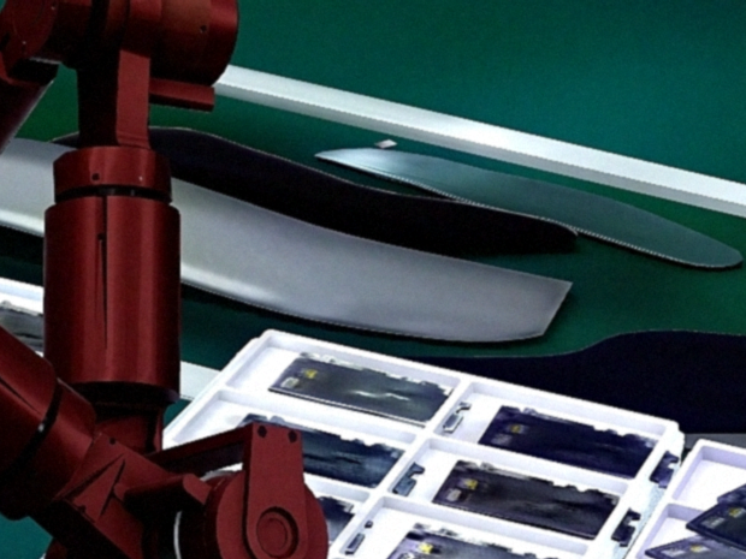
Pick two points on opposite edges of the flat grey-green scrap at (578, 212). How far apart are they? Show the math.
Physical size ≈ 27.9 cm
Opposite edges: (352, 149), (743, 258)
Size in the image = √((743 − 352)² + (258 − 149)²) = 406 px
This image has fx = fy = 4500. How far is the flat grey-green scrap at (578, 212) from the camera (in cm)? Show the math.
Distance from the camera = focal length × physical size ÷ size in the image = 4500 × 27.9 ÷ 406 = 309.2 cm
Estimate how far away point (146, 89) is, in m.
2.19
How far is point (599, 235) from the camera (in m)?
2.91
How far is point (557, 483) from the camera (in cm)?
253.4
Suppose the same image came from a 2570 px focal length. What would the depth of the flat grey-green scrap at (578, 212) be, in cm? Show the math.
Distance from the camera = focal length × physical size ÷ size in the image = 2570 × 27.9 ÷ 406 = 176.6 cm
